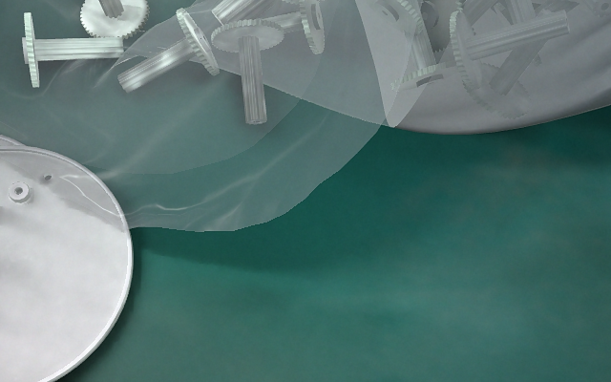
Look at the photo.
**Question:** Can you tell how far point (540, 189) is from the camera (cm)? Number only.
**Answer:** 18.4

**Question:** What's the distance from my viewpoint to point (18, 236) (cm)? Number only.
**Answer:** 17.4

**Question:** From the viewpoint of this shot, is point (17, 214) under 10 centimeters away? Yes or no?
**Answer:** no

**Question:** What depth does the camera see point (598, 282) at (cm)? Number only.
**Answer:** 17.3

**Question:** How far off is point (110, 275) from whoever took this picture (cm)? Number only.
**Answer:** 17.3

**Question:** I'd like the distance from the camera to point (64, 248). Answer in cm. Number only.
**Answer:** 17.5

